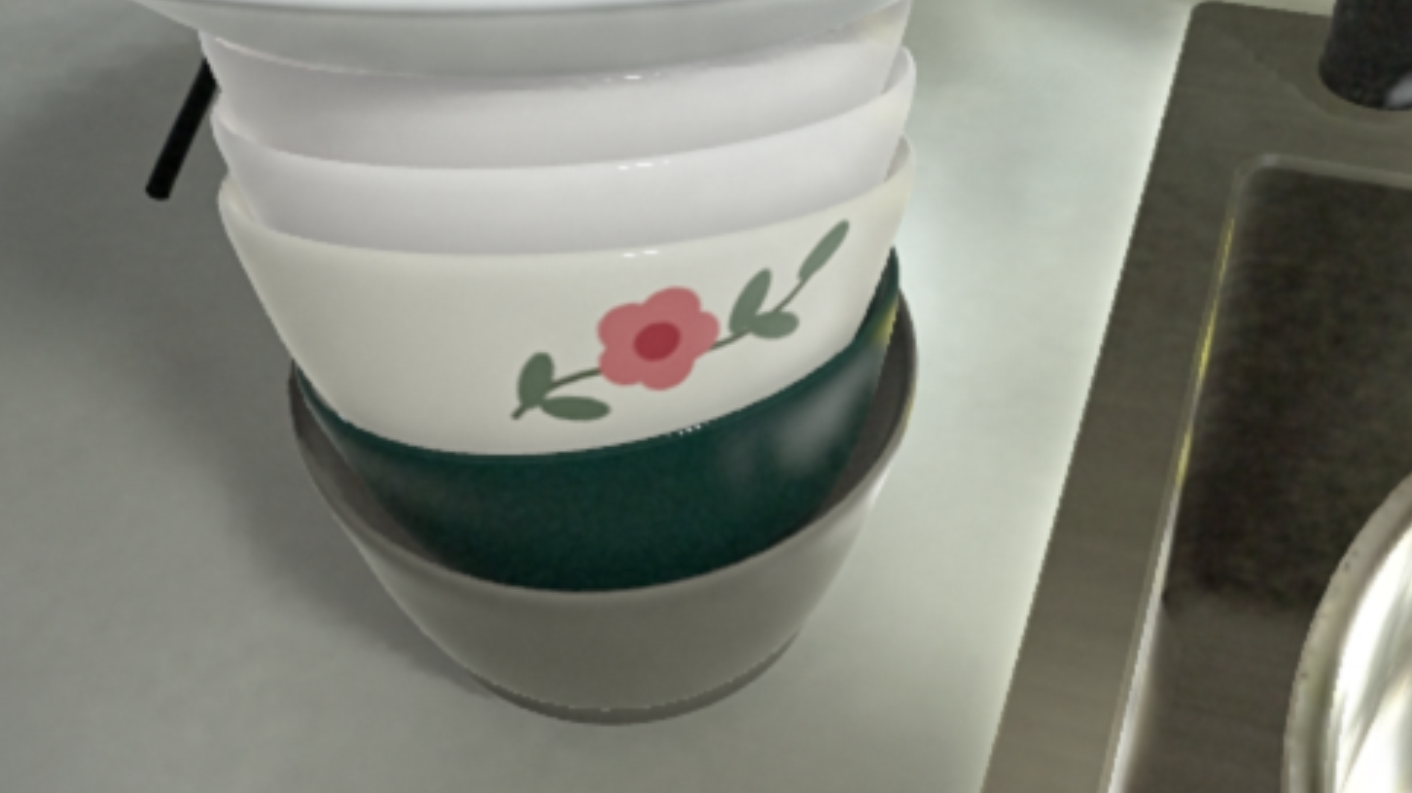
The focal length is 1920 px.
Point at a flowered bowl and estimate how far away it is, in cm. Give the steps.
Pixel: (745, 301)
Edge pixels: (271, 320), (877, 283)
Size in pixels = √((877 − 271)² + (320 − 283)²) = 607 px
Actual size ≈ 10.7 cm
Depth = focal length × actual size / size in pixels = 1920 × 10.7 / 607 = 33.8 cm
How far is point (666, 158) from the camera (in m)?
0.30
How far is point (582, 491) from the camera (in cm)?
32.9
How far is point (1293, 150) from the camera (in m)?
0.52
